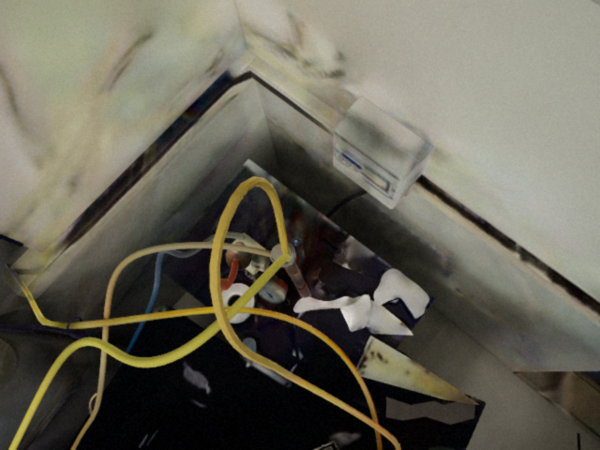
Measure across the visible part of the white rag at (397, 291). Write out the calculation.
Physical size ≈ 12.0 cm
Opposite edges: (379, 284), (427, 303)
Size in pixels = √((427 − 379)² + (303 − 284)²) = 52 px
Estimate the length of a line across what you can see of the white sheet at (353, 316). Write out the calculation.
Physical size ≈ 8.2 cm
Opposite edges: (352, 331), (355, 297)
Size in pixels = √((355 − 352)² + (331 − 297)²) = 34 px
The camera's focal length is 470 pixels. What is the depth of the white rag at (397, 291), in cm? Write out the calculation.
Distance from the camera = focal length × physical size ÷ size in pixels = 470 × 12.0 ÷ 52 = 108.5 cm
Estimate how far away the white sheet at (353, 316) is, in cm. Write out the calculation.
Distance from the camera = focal length × physical size ÷ size in pixels = 470 × 8.2 ÷ 34 = 113.4 cm
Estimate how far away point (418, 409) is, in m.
1.014
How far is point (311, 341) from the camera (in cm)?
109.9
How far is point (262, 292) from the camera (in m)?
0.990
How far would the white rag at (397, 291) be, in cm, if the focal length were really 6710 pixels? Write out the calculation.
Distance from the camera = focal length × physical size ÷ size in pixels = 6710 × 12.0 ÷ 52 = 1548.5 cm
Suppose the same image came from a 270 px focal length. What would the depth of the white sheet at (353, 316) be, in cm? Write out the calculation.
Distance from the camera = focal length × physical size ÷ size in pixels = 270 × 8.2 ÷ 34 = 65.1 cm
